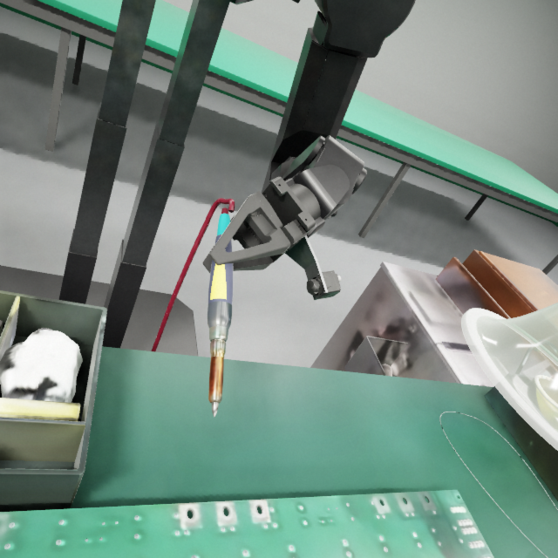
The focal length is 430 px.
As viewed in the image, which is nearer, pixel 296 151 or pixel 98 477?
pixel 98 477

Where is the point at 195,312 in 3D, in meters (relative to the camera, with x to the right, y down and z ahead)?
(-0.336, 0.136, 1.732)

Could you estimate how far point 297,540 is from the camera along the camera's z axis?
1.256 ft

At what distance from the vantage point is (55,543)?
0.307 meters

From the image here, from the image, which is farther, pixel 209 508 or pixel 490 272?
pixel 490 272

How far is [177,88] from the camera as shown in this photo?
0.664 metres

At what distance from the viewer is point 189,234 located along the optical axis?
7.086 feet

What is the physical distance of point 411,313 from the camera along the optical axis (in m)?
1.244

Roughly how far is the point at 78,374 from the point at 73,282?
410 millimetres

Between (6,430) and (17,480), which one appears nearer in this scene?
(17,480)

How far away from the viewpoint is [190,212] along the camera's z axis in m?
2.331

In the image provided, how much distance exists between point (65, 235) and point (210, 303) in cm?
158.7

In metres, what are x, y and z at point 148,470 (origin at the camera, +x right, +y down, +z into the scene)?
(-0.135, 0.198, 0.443)

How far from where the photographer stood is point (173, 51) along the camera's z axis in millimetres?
1962

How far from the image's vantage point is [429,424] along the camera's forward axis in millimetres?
687

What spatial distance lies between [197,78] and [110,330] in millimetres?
569

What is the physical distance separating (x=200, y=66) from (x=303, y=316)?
4.858 ft
